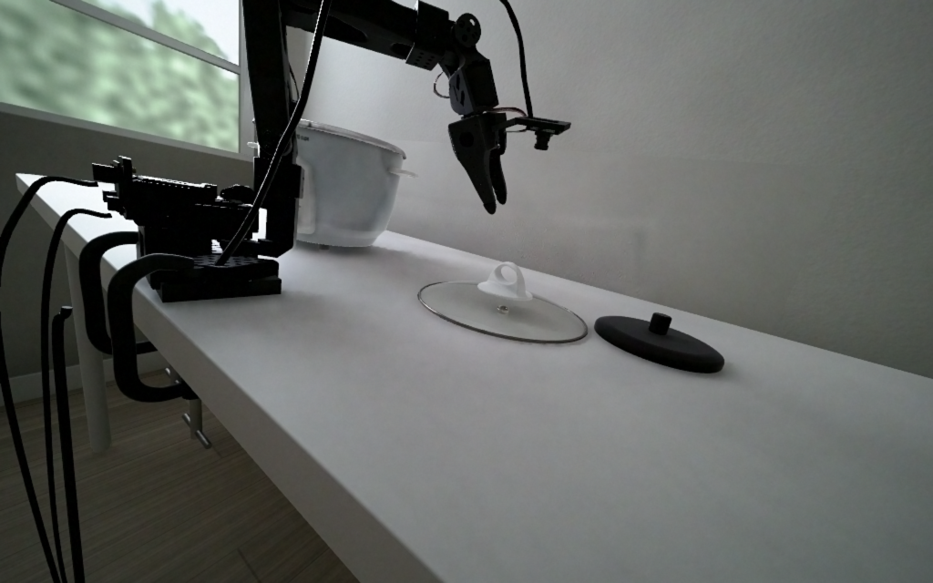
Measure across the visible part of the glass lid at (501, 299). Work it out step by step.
True size ≈ 17.8 cm
Edge pixels: (436, 283), (582, 319)
Size in pixels = √((582 - 436)² + (319 - 283)²) = 150 px
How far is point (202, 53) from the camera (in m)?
1.121
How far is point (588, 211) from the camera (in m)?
0.676
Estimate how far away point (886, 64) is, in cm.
44.1
